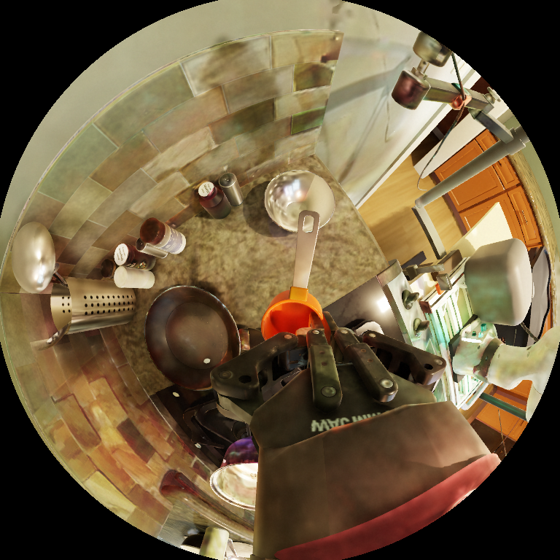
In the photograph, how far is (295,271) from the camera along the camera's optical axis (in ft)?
0.48

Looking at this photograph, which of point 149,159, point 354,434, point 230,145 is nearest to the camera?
point 354,434

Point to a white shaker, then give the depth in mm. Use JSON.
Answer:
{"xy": [144, 281], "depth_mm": 327}

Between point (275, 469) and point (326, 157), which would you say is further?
point (326, 157)

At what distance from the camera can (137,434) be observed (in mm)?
239

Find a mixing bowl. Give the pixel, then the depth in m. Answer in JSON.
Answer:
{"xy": [283, 196], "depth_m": 0.359}

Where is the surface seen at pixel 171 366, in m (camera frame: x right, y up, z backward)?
(-0.221, -0.176, -0.335)

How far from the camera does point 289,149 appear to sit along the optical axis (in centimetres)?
32.5

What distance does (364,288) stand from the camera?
36.4 cm

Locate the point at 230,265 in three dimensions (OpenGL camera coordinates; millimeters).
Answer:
(-95, 27, -365)

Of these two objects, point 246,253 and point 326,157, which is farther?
point 326,157

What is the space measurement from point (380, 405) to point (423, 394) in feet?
0.08

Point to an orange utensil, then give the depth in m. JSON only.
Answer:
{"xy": [297, 306], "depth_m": 0.179}

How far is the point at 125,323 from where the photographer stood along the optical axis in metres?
0.35

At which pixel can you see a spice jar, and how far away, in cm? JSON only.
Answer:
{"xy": [175, 245], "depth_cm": 32.9}

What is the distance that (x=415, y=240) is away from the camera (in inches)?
51.33

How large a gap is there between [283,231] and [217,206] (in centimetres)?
13.1

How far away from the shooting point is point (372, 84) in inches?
8.26

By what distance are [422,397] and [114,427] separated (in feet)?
1.52

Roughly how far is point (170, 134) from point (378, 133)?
1.738 ft

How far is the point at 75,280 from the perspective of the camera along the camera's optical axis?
206 mm

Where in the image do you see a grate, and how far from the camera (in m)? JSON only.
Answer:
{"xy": [197, 433], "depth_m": 0.307}
